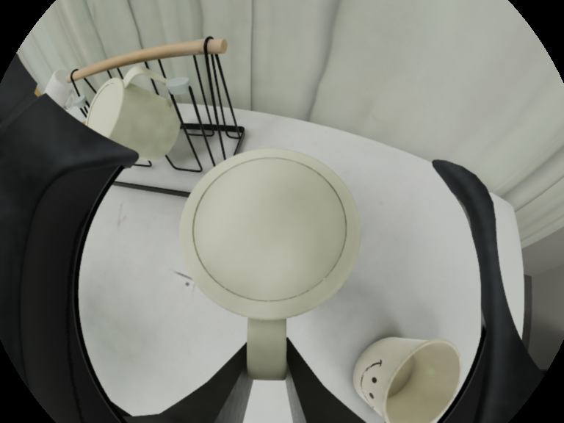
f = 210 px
[INFO] camera-to-black wire cup rack at pixel x=183, y=47 distance (centimetres): 13.5
[INFO] the cream mug at pixel x=277, y=264 z distance from camera (centimetres): 8.2
[INFO] less depth (the spot at pixel x=233, y=81 vs the cream cup at pixel x=425, y=383): cream cup at pixel x=425, y=383
[INFO] deeper object, the spot at pixel x=277, y=263 vs the spot at pixel x=415, y=42: spot at pixel x=415, y=42
[INFO] the spot at pixel x=198, y=95 depth estimate (centimetres): 34.8
[INFO] direct distance the cream cup at pixel x=425, y=383–the black wire cup rack at pixel x=183, y=47 (centimetres): 42.0
[INFO] viewer distance to the spot at pixel x=355, y=51 (centimetres): 21.2
